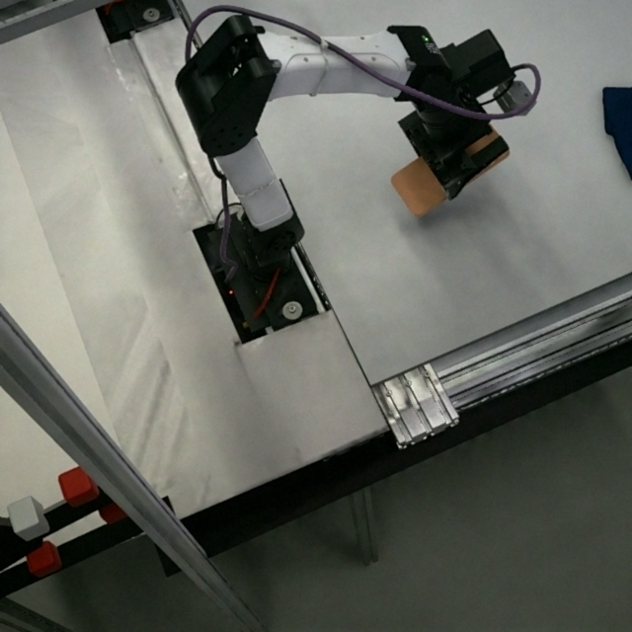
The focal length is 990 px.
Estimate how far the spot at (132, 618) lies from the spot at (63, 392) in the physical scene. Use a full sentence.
Measured in 3D, the distance from the spot at (63, 392) to the spot at (132, 618) is 1.35 meters.

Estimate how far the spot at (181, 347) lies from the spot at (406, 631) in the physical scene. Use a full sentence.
Measured in 3D, the distance from the spot at (406, 631) to the spot at (181, 347) is 0.87 meters.

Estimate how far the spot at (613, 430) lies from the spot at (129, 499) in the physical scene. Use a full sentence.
Measured in 3D, the distance from the spot at (129, 499) to the spot at (613, 430) is 1.34 meters.

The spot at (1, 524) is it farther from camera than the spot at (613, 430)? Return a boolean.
False

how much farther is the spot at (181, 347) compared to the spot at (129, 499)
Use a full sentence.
Subtracting the depth of the spot at (129, 499) from that of the spot at (181, 347) gives 0.38 meters.

